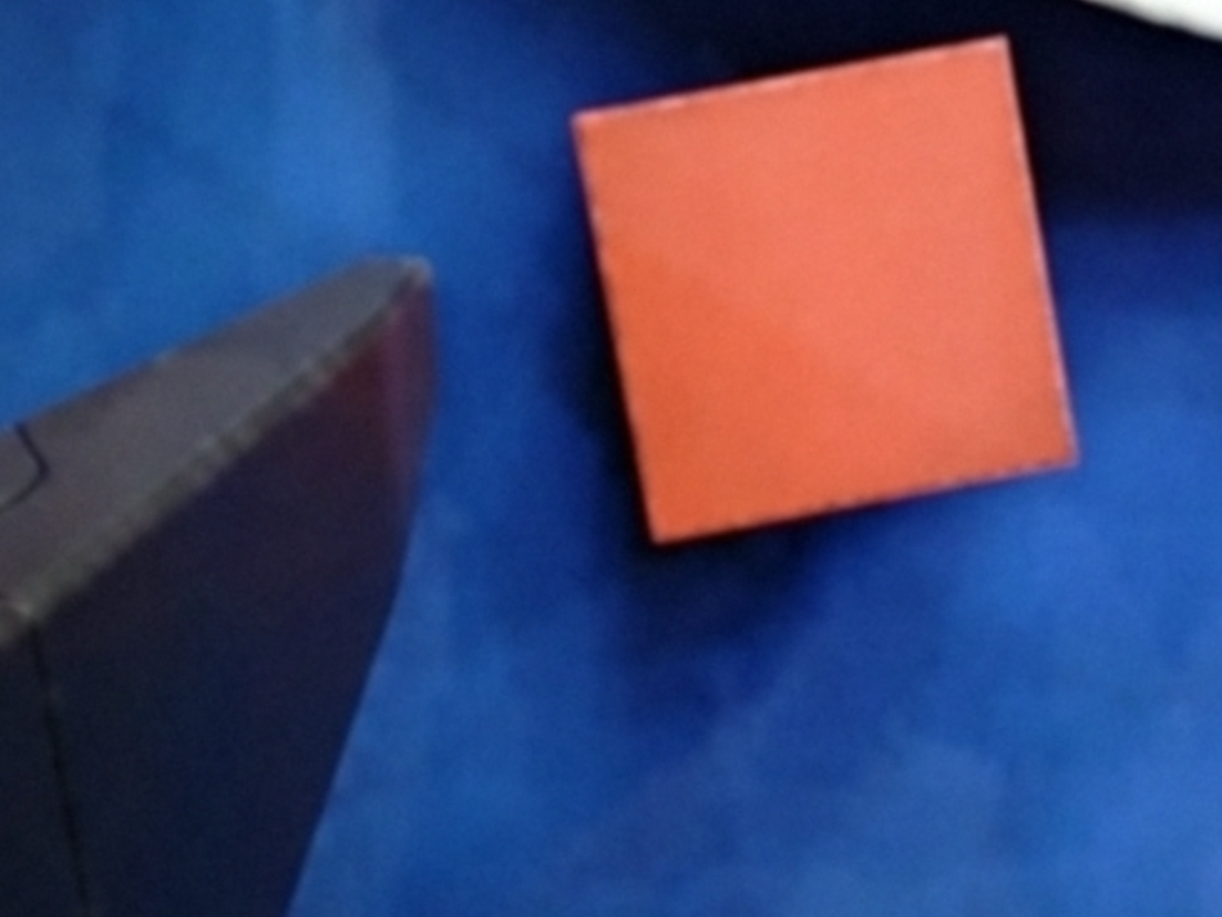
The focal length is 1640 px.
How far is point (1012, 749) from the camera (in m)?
0.144
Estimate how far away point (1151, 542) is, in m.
0.143
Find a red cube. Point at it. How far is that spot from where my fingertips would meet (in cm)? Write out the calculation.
Where the fingertips would meet: at (855, 343), depth ≈ 11.2 cm
Red cube: at (801, 361), depth ≈ 11.4 cm
Ahead = object depth - fingertip depth = 11.4 - 11.2 = 0.2 cm
Right of the fingertips ≈ -0.4 cm
Down from the fingertips ≈ 0.1 cm
Total distance = √(ahead² + right² + down²) = √(0.2² + (-0.4)² + 0.1²) = 0.5 cm
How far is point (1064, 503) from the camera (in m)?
0.143
